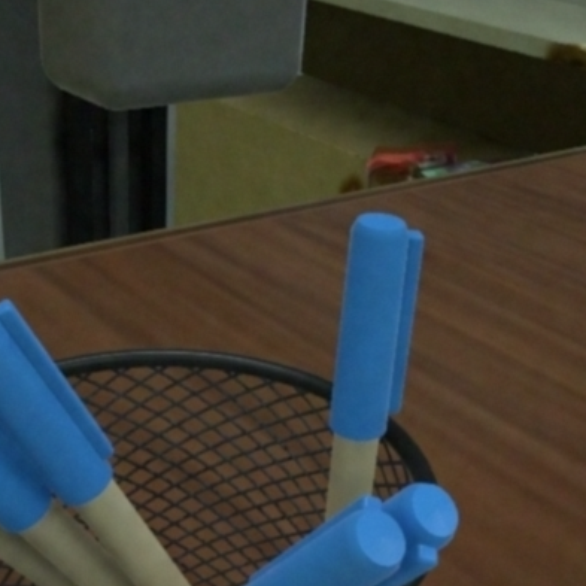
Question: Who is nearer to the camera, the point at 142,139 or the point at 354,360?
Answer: the point at 354,360

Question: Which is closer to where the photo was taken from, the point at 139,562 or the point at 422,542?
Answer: the point at 422,542

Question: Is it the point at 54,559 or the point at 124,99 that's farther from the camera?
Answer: the point at 124,99

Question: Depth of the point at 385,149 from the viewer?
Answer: 1520mm

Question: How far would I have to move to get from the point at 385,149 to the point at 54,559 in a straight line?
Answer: 1393mm

